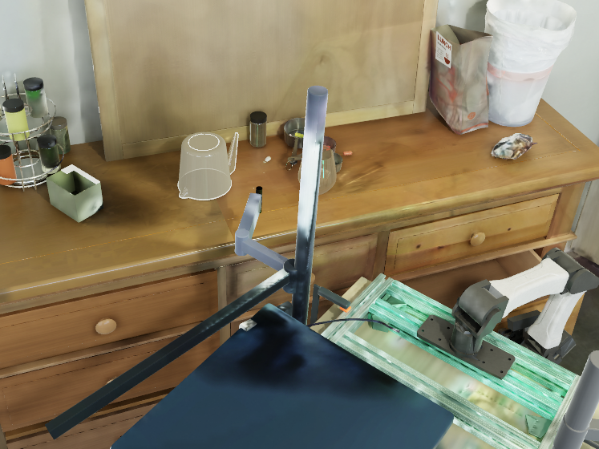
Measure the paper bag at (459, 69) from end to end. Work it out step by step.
Real size: about 28.9 cm
Endpoints: (456, 133), (461, 28)
Size in the image = sqrt((461 - 456)^2 + (133 - 28)^2) = 105 px
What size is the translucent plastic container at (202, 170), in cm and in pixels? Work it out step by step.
Real size: about 16.3 cm
Endpoints: (204, 200), (210, 132)
Size in the image = sqrt((210 - 204)^2 + (200 - 132)^2) = 68 px
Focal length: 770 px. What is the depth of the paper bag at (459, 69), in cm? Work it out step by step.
Depth = focal length * real size / size in the image = 770 * 28.9 / 105 = 211.9 cm
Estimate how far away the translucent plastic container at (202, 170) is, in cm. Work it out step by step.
Depth = focal length * real size / size in the image = 770 * 16.3 / 68 = 184.6 cm
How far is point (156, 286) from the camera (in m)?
1.755
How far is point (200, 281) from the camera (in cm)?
179.4
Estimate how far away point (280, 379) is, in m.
1.308
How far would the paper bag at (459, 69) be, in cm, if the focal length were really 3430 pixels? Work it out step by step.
Depth = focal length * real size / size in the image = 3430 * 28.9 / 105 = 944.1 cm
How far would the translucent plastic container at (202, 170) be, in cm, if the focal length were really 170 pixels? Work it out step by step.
Depth = focal length * real size / size in the image = 170 * 16.3 / 68 = 40.8 cm
